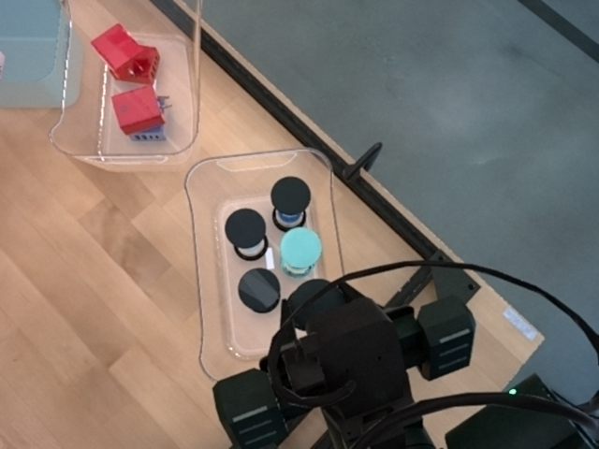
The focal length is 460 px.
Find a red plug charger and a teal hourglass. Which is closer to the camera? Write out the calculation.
Red plug charger: at (127, 55), depth ~ 61.0 cm
Teal hourglass: at (299, 255), depth ~ 51.1 cm
Compare the depths: 51.1 < 61.0
Closer to the camera: teal hourglass
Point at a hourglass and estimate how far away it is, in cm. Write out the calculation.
Location: (295, 200)
Edge pixels: (272, 204), (308, 204)
Span in the image = 308 - 272 = 36 px
Physical span ~ 4.1 cm
Depth = focal length * physical span / span in the image = 460 * 4.1 / 36 = 52.4 cm
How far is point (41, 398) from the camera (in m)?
0.571
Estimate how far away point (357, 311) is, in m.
0.274
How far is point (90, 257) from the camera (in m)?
0.612
